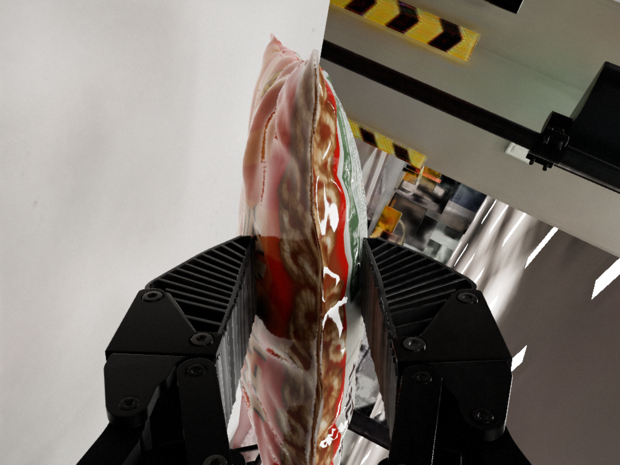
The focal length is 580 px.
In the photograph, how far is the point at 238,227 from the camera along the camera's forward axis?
0.235 metres

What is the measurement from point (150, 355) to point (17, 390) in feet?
1.026

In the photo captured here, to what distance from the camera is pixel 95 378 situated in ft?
1.611

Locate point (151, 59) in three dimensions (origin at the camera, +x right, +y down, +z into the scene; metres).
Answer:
(-0.095, -0.104, 0.346)

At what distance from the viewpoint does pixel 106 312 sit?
45.0 centimetres

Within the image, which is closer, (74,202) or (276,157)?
(276,157)

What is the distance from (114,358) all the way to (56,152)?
0.707ft

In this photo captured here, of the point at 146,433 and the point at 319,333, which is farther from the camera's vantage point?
the point at 319,333

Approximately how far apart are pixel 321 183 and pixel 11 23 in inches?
6.85

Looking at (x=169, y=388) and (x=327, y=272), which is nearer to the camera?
(x=169, y=388)

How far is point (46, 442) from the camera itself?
1.511 feet

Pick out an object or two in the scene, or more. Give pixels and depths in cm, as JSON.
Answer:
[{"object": "red snack bag", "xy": [321, 165], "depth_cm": 14.6}]

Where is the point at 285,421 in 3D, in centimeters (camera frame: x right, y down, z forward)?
(-0.8, 5.8, 17.8)

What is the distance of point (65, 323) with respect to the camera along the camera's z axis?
0.399 meters

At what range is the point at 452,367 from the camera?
122 millimetres

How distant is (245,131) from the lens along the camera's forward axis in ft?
1.790

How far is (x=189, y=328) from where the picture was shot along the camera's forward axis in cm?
13.4

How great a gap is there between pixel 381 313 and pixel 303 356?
0.031 metres
